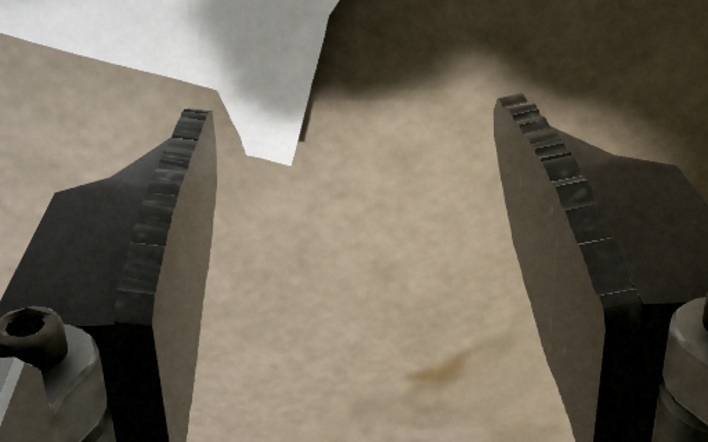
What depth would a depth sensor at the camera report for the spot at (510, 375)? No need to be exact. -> 25 cm.
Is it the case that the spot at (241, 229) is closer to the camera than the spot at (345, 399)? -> Yes.
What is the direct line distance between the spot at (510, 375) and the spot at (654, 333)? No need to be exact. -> 17 cm.
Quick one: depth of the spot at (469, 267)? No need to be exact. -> 23 cm.
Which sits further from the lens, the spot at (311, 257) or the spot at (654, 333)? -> The spot at (311, 257).
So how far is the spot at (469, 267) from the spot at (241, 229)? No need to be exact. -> 5 cm.
